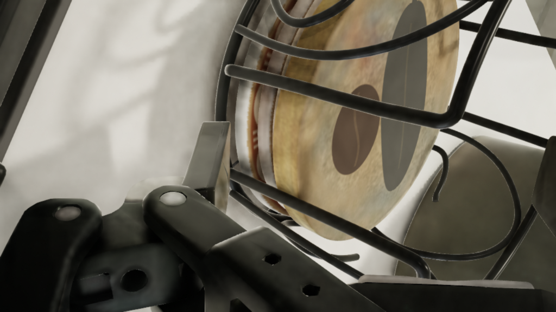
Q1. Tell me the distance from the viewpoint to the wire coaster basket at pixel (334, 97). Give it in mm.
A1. Roughly 150 mm

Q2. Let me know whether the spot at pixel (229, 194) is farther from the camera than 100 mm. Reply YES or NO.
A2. YES

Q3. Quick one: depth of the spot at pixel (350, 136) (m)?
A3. Roughly 0.18 m

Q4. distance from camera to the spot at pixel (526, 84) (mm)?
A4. Roughly 436 mm

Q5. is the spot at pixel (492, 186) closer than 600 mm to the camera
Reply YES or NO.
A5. YES

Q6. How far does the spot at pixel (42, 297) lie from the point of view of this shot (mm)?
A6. Roughly 87 mm

